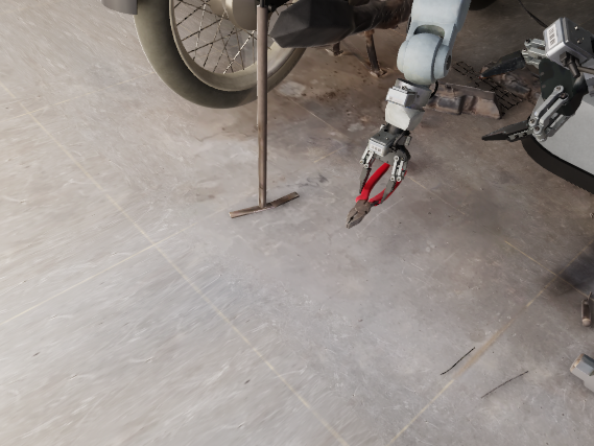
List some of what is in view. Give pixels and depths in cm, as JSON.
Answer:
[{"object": "rough elongated block", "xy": [446, 95], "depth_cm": 152.3}, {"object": "red handled pliers", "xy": [361, 206], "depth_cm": 109.3}]

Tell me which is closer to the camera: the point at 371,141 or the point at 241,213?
the point at 371,141

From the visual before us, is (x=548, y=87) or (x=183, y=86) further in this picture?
(x=183, y=86)

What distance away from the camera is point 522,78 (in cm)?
163.0

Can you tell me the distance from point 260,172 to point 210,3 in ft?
1.397

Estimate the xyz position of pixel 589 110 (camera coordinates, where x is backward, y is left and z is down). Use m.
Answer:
(-1.154, -0.668, -0.257)

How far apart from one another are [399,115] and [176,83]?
0.510 meters

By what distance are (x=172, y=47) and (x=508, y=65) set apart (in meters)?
0.718

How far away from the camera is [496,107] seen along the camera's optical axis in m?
1.509

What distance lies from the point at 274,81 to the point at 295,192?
350 mm

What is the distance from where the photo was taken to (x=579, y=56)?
0.561 metres

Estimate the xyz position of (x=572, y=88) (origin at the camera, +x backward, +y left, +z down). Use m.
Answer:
(-0.595, -0.324, -0.158)

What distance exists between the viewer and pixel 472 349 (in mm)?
954

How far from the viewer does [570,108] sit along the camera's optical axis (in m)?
0.598

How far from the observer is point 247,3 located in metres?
1.175

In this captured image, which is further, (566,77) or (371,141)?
(371,141)

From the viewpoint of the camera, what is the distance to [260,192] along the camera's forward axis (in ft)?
3.826

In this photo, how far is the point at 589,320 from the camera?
0.999m
